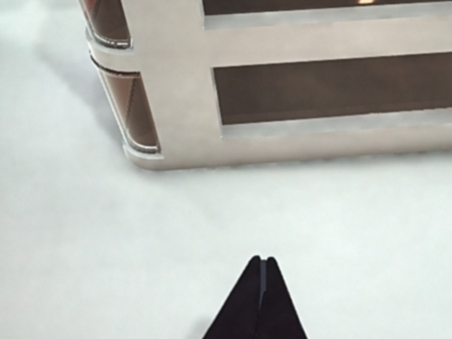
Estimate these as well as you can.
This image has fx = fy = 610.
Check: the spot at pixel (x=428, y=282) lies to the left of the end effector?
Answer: no
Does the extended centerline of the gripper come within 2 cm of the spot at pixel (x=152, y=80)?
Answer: no
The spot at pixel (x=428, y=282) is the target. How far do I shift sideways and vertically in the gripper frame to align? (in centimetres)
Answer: 4.6 cm right / 6.5 cm down
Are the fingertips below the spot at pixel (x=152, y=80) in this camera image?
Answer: yes
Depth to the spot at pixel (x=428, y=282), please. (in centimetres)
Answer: 19.5 cm
